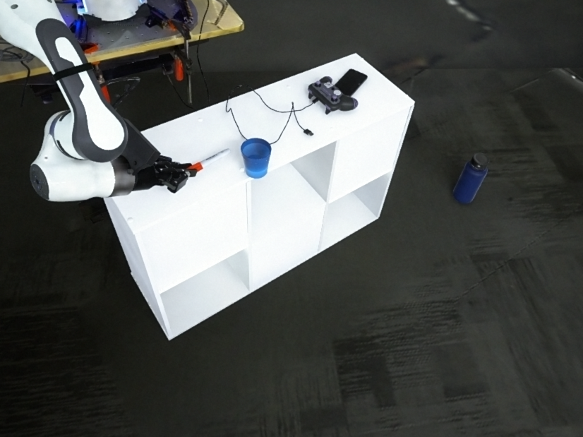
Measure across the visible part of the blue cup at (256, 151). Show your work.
Actual size ~ 10.3 cm
Edges: (256, 137), (256, 178)
Size in the image = 178 - 137 = 41 px
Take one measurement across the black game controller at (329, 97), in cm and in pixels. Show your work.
Actual size ~ 13.2 cm
Edges: (313, 83), (346, 111)
Size in the image = sqrt((346 - 313)**2 + (111 - 83)**2) = 43 px
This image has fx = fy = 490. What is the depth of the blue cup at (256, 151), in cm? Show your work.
Depth = focal length * actual size / size in the image = 490 * 10.3 / 41 = 123.1 cm
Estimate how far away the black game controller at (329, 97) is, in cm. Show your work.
Depth = focal length * actual size / size in the image = 490 * 13.2 / 43 = 150.4 cm
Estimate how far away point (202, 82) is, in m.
2.421
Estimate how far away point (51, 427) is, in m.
1.373
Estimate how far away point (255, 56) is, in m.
2.611
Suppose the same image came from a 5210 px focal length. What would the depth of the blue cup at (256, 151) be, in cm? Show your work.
Depth = focal length * actual size / size in the image = 5210 * 10.3 / 41 = 1308.9 cm
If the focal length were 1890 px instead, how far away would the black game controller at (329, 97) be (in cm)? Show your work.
Depth = focal length * actual size / size in the image = 1890 * 13.2 / 43 = 580.2 cm
